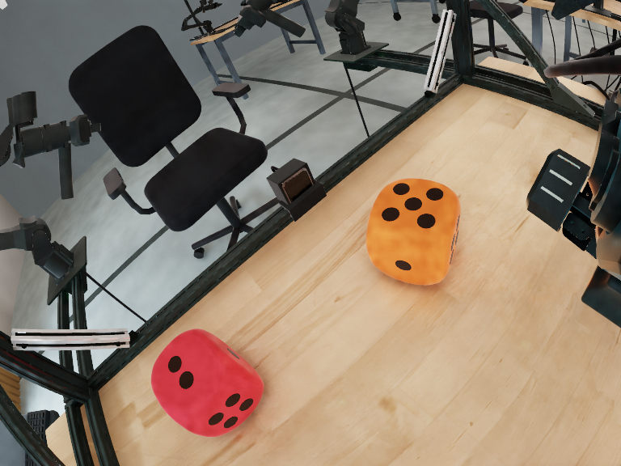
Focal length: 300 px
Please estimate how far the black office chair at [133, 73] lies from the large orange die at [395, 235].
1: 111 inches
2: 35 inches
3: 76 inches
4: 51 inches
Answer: 4
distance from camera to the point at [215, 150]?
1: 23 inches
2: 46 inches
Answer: 2
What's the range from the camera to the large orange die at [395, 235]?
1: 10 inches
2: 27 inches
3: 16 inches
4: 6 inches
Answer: 1
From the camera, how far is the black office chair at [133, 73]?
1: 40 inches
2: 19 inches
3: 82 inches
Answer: 1
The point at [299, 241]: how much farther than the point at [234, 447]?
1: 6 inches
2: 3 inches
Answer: 1
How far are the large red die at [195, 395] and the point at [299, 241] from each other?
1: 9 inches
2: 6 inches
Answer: 1
